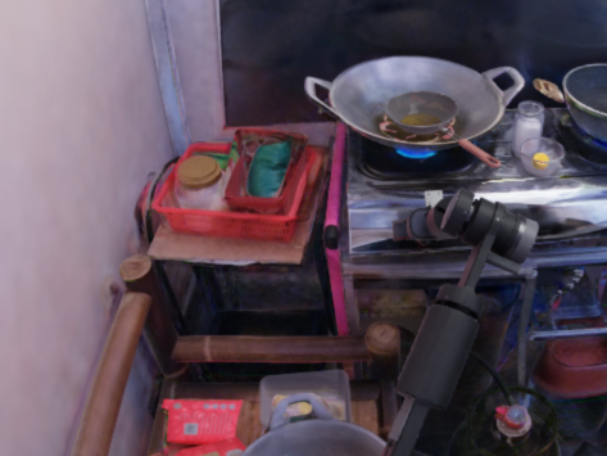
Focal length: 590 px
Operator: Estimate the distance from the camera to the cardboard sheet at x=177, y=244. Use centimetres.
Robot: ~116.8 cm
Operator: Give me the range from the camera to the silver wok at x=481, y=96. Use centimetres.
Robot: ~112.5 cm
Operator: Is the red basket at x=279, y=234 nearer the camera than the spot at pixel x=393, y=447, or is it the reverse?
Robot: the spot at pixel x=393, y=447
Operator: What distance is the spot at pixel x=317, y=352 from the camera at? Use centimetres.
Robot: ~116.5 cm
